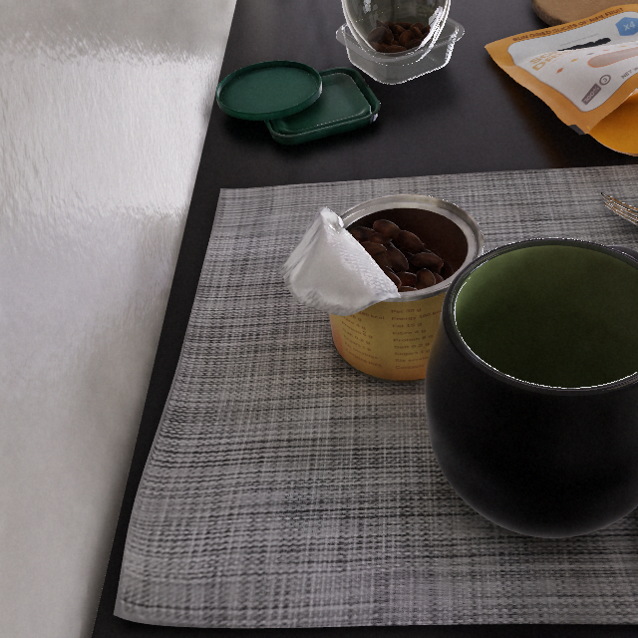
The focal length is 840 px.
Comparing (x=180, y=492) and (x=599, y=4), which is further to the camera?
(x=599, y=4)

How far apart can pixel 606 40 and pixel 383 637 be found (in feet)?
1.736

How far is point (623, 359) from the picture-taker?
0.379 meters

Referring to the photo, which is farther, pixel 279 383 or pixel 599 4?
pixel 599 4

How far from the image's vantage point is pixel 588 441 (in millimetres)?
302

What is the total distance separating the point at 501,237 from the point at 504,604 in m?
0.248

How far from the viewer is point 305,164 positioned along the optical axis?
0.615 metres

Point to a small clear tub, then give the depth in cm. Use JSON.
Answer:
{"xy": [398, 67], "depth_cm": 66.7}

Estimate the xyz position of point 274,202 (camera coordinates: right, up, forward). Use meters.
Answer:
(-0.031, 0.080, 0.579)

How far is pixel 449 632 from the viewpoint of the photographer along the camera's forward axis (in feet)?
1.145

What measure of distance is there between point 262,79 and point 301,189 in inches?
6.16

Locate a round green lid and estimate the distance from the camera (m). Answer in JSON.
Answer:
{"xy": [246, 98], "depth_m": 0.674}

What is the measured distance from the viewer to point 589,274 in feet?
1.176

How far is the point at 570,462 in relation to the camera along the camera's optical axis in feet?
1.008

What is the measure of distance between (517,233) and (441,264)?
3.80 inches

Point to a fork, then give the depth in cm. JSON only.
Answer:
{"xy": [620, 210], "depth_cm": 50.9}

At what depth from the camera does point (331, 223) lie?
44.0 cm

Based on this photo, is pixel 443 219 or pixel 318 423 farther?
pixel 443 219

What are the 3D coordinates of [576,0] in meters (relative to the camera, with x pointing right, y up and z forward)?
(0.227, 0.281, 0.738)

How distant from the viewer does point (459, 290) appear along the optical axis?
1.109 ft

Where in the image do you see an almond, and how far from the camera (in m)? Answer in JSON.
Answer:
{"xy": [429, 262], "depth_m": 0.456}
